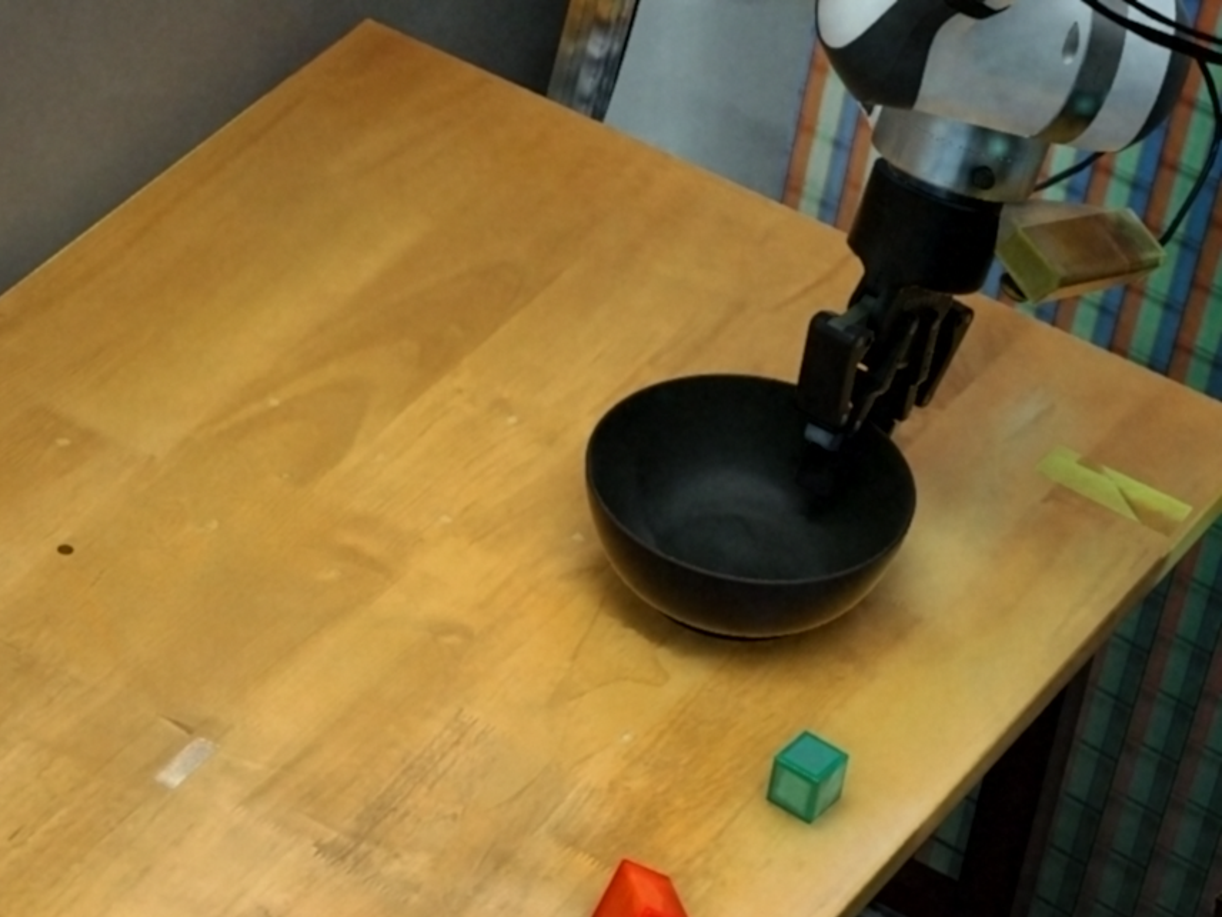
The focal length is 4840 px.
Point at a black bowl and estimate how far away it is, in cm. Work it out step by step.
Location: (674, 444)
Endpoints: (591, 435), (883, 573)
Size in pixels = √((883 - 591)² + (573 - 435)²) = 323 px
Actual size ≈ 17.3 cm
Distance = focal length × actual size / size in pixels = 4840 × 17.3 / 323 = 259.2 cm
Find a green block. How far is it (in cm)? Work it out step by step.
Location: (813, 792)
Endpoints: (786, 812), (827, 741)
Size in pixels = √((827 - 786)² + (812 - 741)²) = 82 px
Actual size ≈ 4.0 cm
Distance = focal length × actual size / size in pixels = 4840 × 4.0 / 82 = 236.1 cm
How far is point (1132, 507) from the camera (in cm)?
259.4
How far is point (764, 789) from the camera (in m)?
2.392
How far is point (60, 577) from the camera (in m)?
2.455
